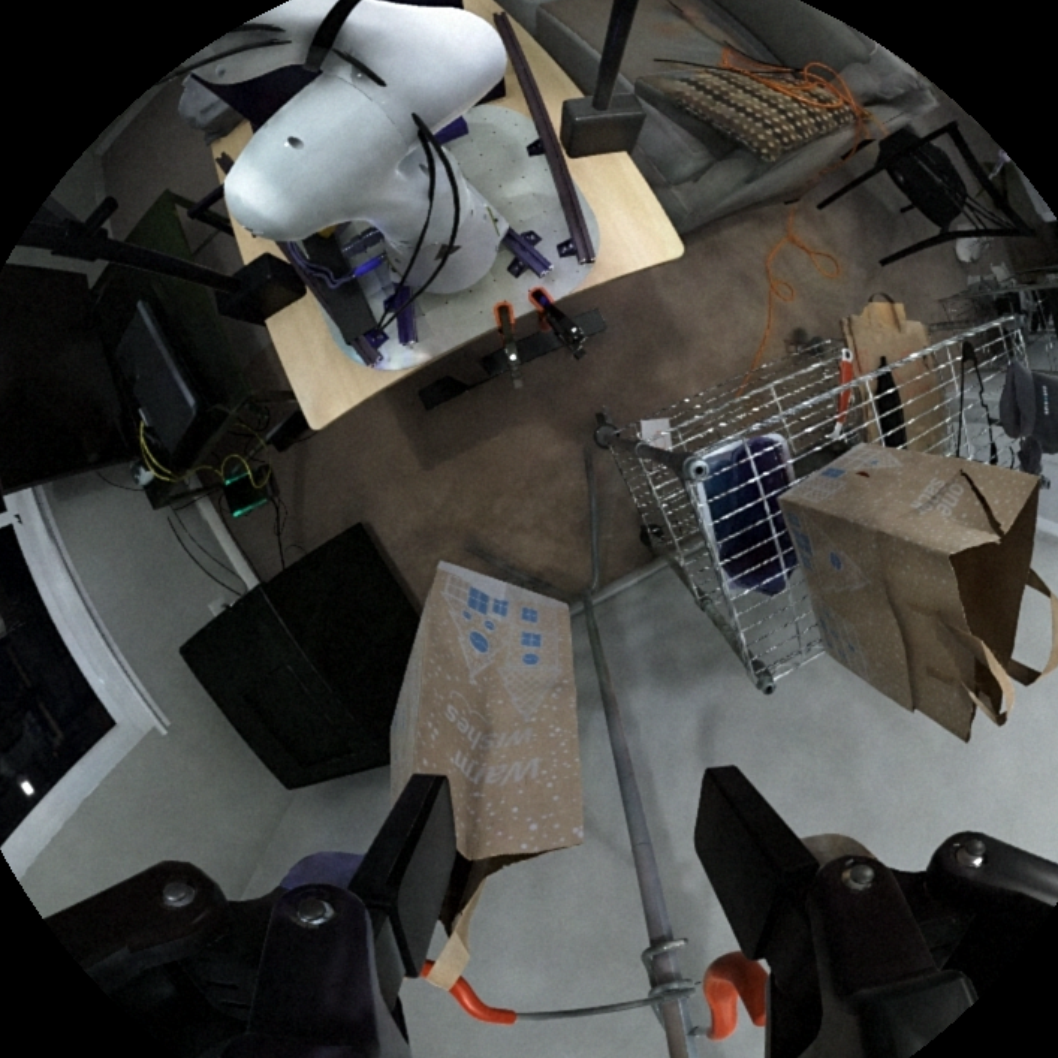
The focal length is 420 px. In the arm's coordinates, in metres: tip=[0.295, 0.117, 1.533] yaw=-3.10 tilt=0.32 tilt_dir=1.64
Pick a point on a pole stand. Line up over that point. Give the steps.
Pole stand: pixel (671, 1007)
Going straight down, the gripper lands at: (541, 444)
Error right in the image ~ 0.120 m
Error up in the image ~ -0.428 m
Image right, in the arm's axes = (cos(yaw), sin(yaw)) = (cos(-3.10), sin(-3.10)) = (-0.999, -0.042)
Image up, in the arm's axes = (-sin(yaw), cos(yaw)) = (0.042, -0.999)
Move = error right * image right + error up * image up = 0.120 * (-0.999, -0.042) + (-0.428) * (0.042, -0.999) = (-0.138, 0.423) m
Target = tip + move = (0.295, 0.117) + (-0.138, 0.423) = (0.157, 0.540) m
Length of the move = sqrt((-0.138)**2 + 0.423**2) = 0.445 m
Lined up to begin with (within 0.02 m)? 0.445 >= 0.02, so no
